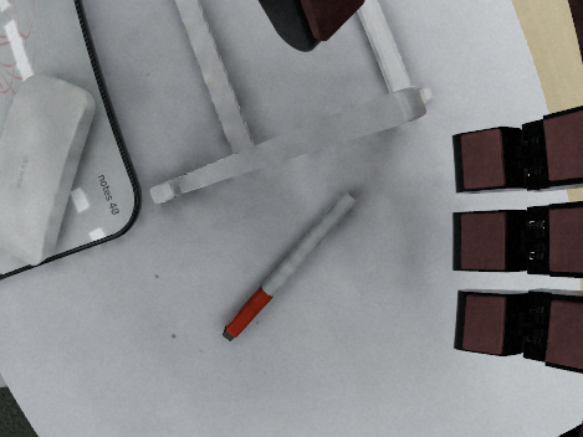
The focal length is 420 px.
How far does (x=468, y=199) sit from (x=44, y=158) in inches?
10.81

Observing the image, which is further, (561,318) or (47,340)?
(47,340)

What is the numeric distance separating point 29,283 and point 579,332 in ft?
1.132

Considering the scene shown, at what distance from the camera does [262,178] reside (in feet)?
0.872

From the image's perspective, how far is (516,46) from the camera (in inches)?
9.68

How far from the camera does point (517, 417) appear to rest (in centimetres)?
30.2

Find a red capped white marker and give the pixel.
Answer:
(311, 242)

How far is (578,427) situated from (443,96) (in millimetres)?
1410

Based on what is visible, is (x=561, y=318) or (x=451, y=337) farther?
(x=451, y=337)

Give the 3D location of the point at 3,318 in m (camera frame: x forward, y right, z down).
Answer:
(0.290, -0.239, 0.087)

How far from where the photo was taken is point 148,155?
0.865 ft

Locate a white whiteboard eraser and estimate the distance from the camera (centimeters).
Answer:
[46, 103], 22.5 centimeters

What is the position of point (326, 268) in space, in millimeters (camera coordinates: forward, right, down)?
(277, 23, 33)

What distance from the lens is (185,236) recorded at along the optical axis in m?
0.274

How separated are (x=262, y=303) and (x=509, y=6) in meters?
0.263

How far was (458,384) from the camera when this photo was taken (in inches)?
11.58

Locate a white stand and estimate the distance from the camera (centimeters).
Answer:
[399, 108], 11.9 centimeters

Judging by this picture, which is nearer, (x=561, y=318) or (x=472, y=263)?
(x=561, y=318)

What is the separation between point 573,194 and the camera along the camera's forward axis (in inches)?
11.30

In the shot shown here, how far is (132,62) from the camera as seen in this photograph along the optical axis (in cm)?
25.2
